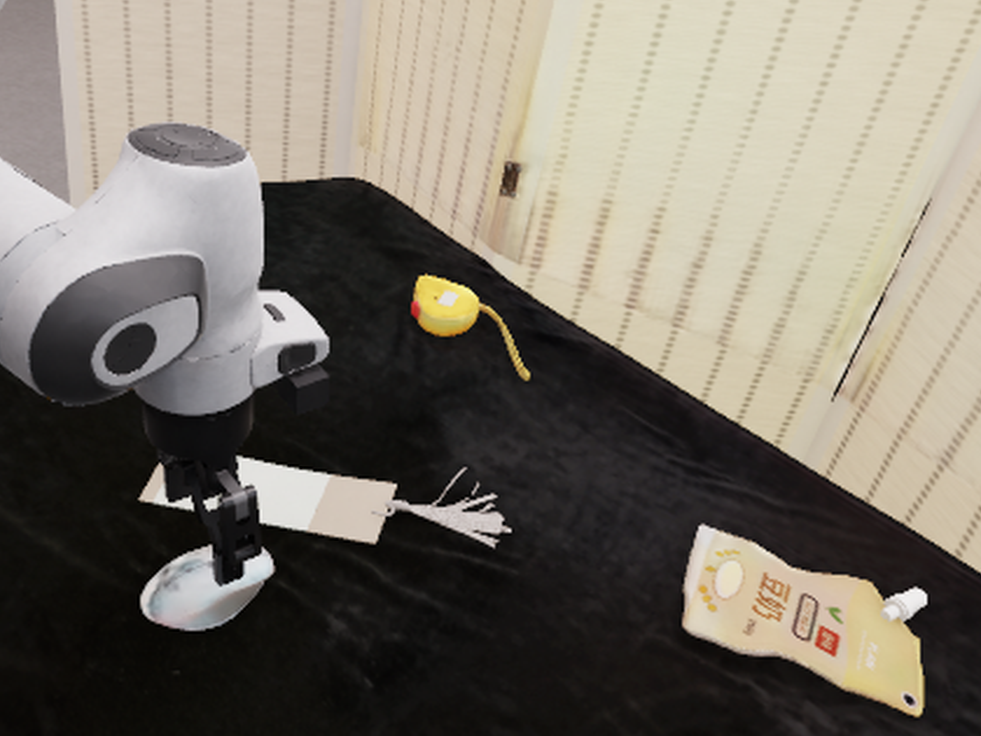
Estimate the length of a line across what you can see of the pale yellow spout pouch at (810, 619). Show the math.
Actual size ≈ 18.8 cm
Edge pixels: (687, 576), (920, 658)
Size in pixels = √((920 - 687)² + (658 - 576)²) = 247 px
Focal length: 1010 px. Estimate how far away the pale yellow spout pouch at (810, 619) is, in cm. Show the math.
Distance = focal length · actual size / size in pixels = 1010 · 18.8 / 247 = 76.9 cm
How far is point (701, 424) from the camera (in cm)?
103.0
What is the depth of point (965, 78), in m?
1.15
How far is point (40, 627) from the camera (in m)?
0.77
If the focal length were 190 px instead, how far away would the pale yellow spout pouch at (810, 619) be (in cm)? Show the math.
Distance = focal length · actual size / size in pixels = 190 · 18.8 / 247 = 14.5 cm
